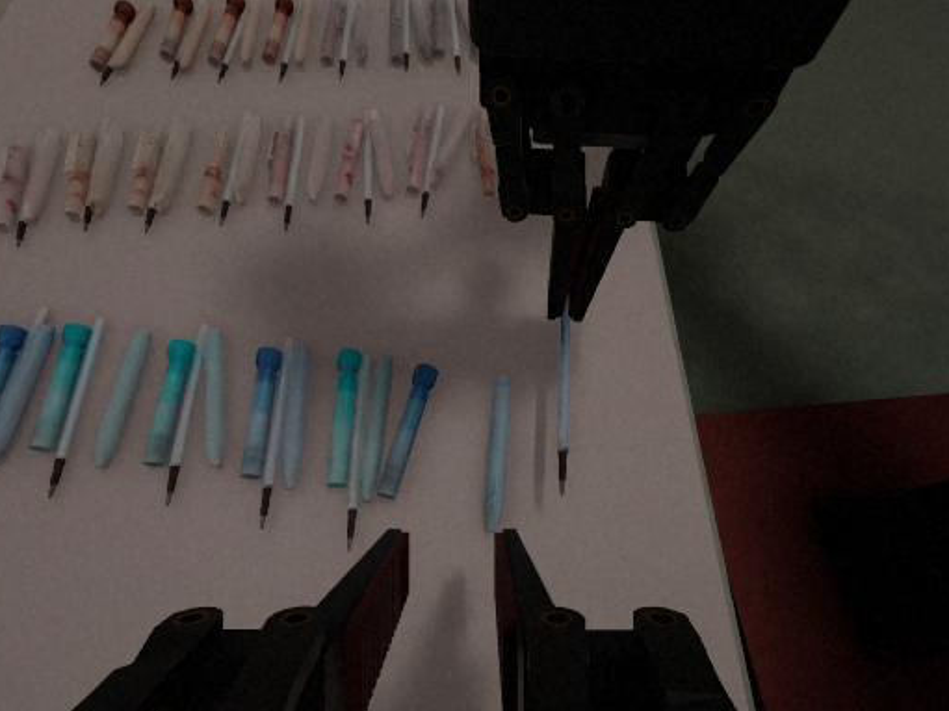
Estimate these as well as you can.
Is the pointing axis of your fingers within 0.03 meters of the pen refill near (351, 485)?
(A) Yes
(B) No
B

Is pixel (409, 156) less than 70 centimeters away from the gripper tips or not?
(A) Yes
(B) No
A

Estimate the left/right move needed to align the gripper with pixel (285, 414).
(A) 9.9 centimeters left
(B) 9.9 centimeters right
A

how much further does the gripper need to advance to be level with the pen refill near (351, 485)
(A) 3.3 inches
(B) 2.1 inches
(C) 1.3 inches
A

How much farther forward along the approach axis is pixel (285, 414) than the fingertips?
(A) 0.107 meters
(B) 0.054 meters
A

